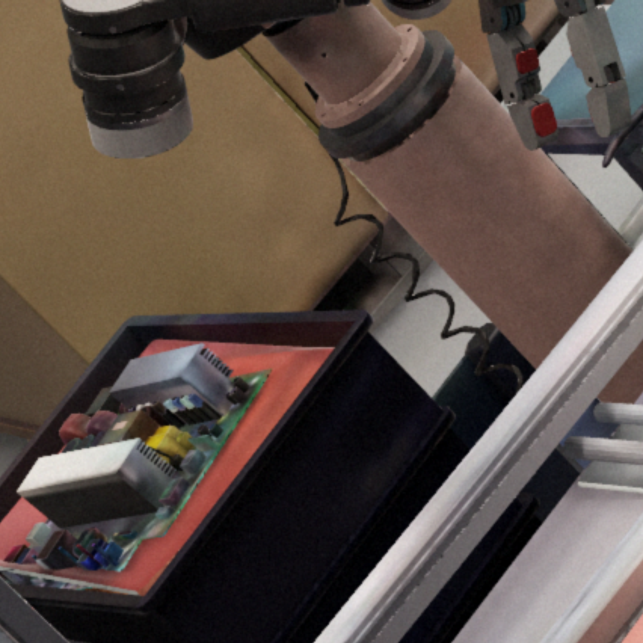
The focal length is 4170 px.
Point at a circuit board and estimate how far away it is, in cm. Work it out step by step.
Position in the image: (92, 482)
Edges: (52, 569), (203, 344)
Apparent size = sqrt((203 - 52)^2 + (569 - 344)^2) = 271 px
Real size: about 30.2 cm
Distance = focal length * real size / apparent size = 4170 * 30.2 / 271 = 464.7 cm
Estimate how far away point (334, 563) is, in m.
4.491
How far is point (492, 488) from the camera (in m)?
3.760
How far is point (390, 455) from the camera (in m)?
4.539
